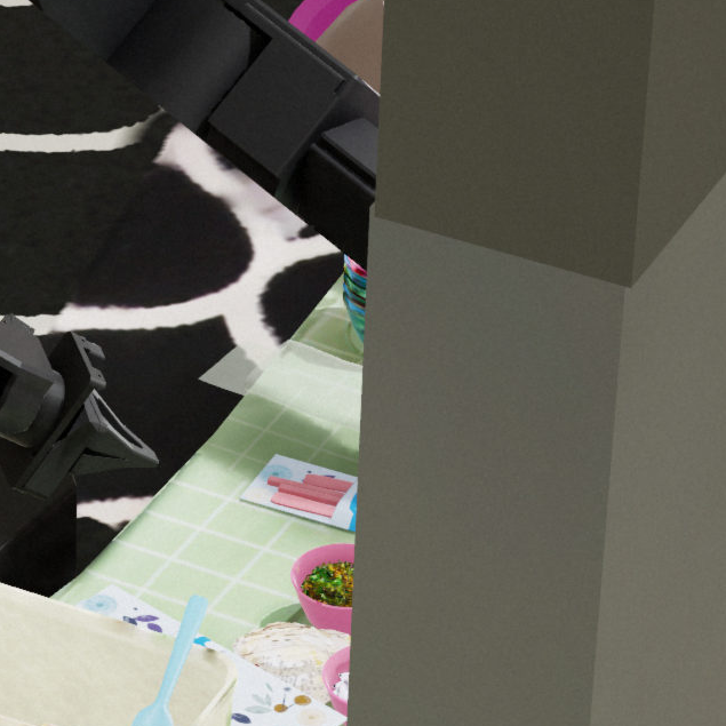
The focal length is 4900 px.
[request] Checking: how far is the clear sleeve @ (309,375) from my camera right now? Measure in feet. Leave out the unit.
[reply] 11.8
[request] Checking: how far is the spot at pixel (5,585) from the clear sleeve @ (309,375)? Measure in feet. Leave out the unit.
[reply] 1.5
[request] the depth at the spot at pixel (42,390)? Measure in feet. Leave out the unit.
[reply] 11.0
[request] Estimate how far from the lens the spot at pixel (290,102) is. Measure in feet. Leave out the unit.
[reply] 11.4
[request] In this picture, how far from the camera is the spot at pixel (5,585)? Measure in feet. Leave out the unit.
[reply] 10.5
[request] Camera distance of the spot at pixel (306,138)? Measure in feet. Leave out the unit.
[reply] 11.4
